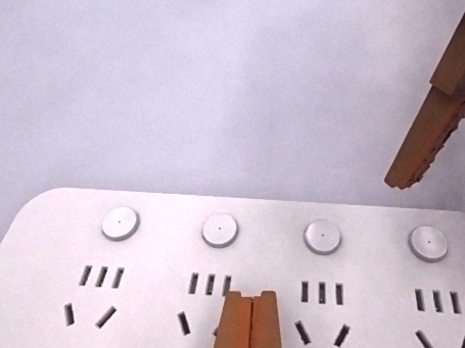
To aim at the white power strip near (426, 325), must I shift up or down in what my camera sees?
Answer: down
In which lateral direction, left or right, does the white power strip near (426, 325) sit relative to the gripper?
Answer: right
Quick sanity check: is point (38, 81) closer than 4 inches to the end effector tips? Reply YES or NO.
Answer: NO
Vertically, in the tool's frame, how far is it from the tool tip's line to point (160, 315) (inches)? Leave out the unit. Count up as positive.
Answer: -0.9
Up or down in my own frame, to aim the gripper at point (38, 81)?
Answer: up
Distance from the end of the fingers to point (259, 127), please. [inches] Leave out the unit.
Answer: 5.4
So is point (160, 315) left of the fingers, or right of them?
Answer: left
